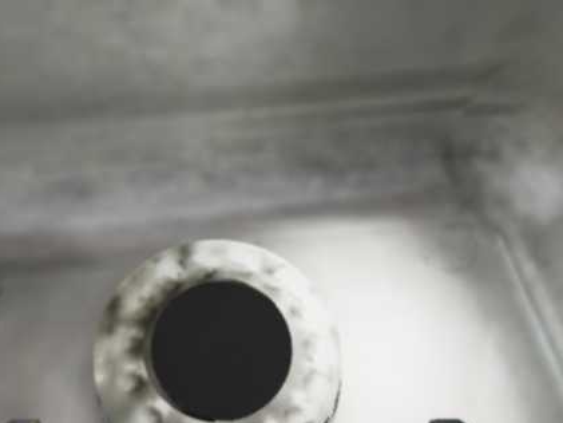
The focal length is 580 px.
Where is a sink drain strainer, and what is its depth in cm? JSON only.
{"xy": [189, 394], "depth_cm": 16.2}
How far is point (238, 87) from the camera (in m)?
0.200
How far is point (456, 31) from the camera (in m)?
0.190
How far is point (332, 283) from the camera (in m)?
0.216
